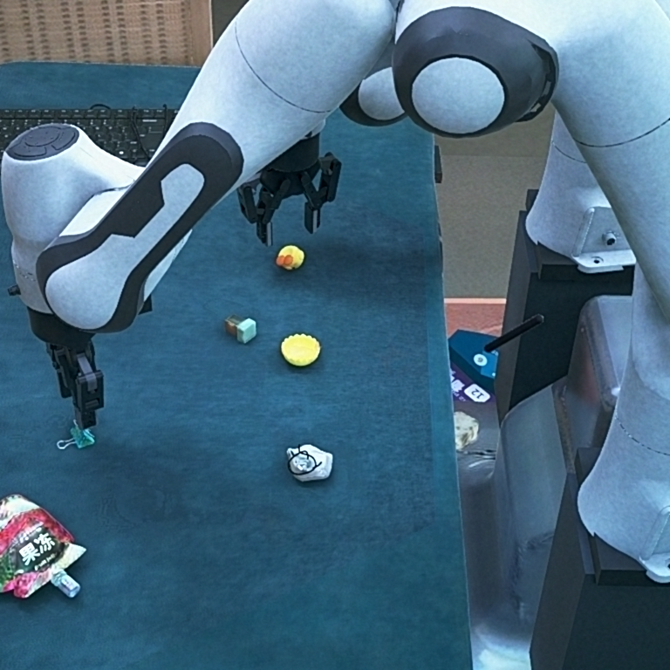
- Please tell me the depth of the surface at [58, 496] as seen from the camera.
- The surface at [58, 496] sits about 1.38m away.
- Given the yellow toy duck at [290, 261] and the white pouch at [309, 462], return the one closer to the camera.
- The white pouch sits closer.
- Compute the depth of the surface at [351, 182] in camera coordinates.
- Around 1.84m.
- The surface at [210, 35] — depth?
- Around 2.10m.
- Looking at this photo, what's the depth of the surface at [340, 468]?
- Close to 1.42m.
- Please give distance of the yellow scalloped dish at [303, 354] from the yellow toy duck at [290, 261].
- 0.16m
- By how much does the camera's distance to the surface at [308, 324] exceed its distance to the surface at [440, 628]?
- Depth difference is 0.34m.
